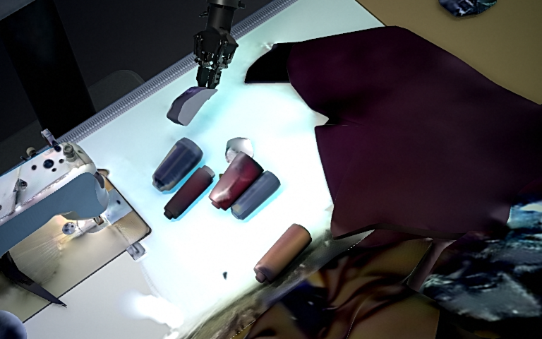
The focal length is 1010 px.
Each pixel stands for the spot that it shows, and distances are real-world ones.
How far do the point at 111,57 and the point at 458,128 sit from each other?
1.491 metres

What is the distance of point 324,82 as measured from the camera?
2.051 meters

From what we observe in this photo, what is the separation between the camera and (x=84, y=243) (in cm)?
191.6

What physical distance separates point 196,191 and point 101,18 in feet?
4.829

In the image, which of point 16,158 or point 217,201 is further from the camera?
point 16,158

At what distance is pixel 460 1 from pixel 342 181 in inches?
20.83

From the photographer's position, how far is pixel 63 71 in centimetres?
213.7

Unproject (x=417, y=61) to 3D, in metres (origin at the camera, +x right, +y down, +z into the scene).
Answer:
(0.298, -0.219, 2.060)

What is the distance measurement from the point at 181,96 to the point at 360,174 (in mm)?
375

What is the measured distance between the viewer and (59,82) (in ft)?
7.053

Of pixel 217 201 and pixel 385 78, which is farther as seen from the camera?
pixel 385 78

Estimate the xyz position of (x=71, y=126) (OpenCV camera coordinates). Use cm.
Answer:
(-44.9, -9.6, 227.5)

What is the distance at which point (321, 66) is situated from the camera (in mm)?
2077

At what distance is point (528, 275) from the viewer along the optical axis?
5.695 feet

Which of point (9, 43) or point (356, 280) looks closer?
point (356, 280)

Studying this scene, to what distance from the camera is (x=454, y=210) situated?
1861 mm

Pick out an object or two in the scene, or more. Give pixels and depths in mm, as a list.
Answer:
- dark maroon cylinder (183, 200): 1915 mm
- slate-blue tapered cylinder (262, 192): 1906 mm
- large black scissors (8, 268): 1889 mm
- brown cylinder (292, 248): 1829 mm
- dark purple block (179, 113): 1918 mm

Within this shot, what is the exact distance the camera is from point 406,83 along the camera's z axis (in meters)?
2.029
